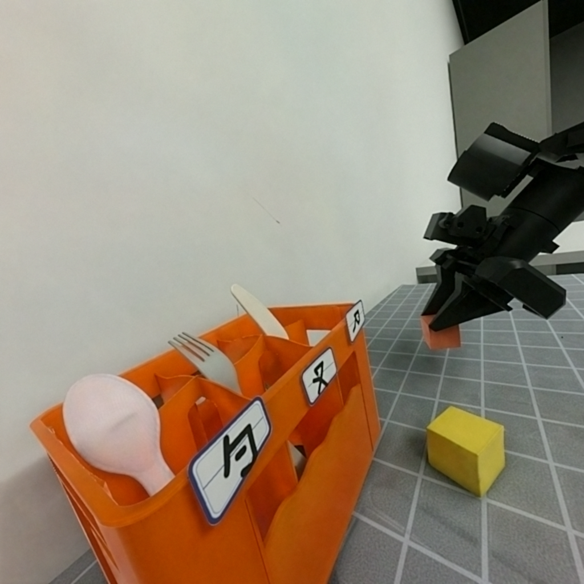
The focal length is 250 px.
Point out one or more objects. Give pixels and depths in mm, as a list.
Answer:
- pink spoon (107,425): 111 mm
- grey fork (218,367): 157 mm
- orange red cube (447,340): 307 mm
- white knife (245,301): 195 mm

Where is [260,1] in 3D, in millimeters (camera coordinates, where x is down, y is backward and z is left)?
(-424, -359, 46)

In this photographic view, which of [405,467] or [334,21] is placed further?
[334,21]

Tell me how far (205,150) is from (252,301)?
19.9cm

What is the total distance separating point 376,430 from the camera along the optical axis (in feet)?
0.727

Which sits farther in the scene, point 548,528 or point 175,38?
point 175,38

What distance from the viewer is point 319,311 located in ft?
0.783

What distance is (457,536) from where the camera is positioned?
149 mm

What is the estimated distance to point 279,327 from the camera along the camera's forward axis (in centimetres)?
21.7

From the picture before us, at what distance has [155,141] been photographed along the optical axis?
0.794ft

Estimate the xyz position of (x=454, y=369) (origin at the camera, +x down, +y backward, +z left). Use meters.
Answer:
(0.096, -0.304, -0.201)

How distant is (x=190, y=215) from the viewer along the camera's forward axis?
26.5 centimetres

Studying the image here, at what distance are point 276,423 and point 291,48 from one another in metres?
0.552

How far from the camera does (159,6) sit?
251 millimetres

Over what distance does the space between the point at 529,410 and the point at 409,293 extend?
456mm

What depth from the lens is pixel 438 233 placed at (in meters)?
0.277

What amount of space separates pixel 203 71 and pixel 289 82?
174mm

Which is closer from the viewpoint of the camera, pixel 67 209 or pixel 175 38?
pixel 67 209
